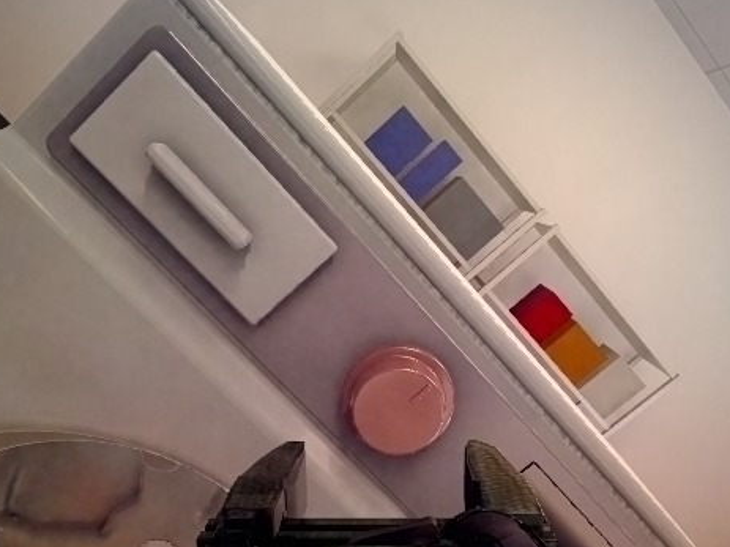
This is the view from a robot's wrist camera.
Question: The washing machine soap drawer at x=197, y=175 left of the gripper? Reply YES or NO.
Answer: YES.

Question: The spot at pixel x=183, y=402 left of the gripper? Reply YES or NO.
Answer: YES.

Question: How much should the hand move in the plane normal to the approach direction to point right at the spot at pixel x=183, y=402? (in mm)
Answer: Left by 85 mm / up by 14 mm.

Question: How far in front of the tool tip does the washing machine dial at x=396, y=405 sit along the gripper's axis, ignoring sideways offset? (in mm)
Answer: 30 mm.

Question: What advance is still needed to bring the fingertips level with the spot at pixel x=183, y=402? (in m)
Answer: 0.032 m.

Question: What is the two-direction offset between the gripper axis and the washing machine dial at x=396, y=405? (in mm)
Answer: Right by 3 mm / up by 14 mm.

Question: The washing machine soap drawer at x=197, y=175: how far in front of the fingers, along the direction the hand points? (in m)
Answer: 0.040 m.

